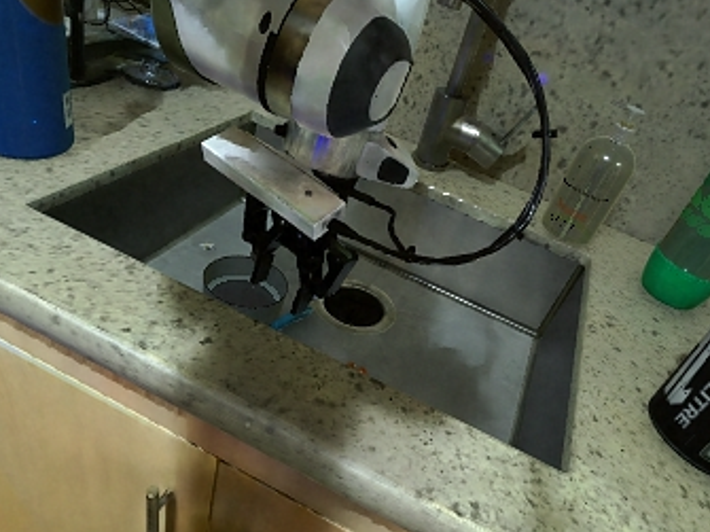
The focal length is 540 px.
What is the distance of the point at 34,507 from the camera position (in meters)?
0.680

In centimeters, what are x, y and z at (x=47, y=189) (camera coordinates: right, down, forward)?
(-29.4, -7.0, 53.0)

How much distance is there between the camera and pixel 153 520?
49.8cm

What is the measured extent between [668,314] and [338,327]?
411mm

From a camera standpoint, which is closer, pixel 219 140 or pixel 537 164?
pixel 219 140

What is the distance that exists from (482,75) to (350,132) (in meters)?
0.462

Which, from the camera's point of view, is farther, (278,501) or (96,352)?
(278,501)

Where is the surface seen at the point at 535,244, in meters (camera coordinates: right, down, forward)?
(0.250, -0.026, 0.739)

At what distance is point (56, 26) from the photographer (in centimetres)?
51.8

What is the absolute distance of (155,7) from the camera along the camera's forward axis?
0.381 meters

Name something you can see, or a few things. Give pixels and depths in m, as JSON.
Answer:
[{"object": "green bottle", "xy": [668, 272], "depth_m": 0.637}, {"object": "blue water bottle", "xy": [22, 64], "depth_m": 0.507}, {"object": "dish rack", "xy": [90, 32], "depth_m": 0.745}]

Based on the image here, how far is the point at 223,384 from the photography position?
1.270ft

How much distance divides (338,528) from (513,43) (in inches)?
15.49

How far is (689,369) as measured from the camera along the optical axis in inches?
17.35

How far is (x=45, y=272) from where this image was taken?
43.7 cm

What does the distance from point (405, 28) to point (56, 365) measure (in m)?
0.422

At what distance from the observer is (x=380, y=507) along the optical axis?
13.96 inches
